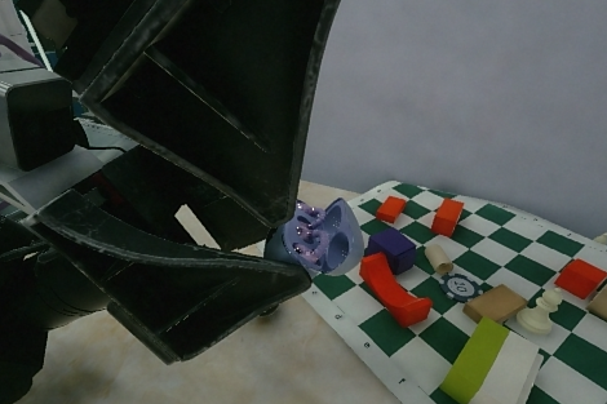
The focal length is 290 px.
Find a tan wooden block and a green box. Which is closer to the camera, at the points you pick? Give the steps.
Tan wooden block: pixel (505, 303), depth: about 27.5 cm
Green box: pixel (469, 376), depth: about 20.7 cm
Depths: 20.7 < 27.5
Closer to the camera: green box
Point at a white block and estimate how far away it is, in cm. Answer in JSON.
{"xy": [513, 390], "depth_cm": 19.8}
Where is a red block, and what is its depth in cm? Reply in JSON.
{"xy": [574, 274], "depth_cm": 28.8}
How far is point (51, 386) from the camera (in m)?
0.254
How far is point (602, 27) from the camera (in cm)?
30.3
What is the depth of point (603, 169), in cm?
36.0
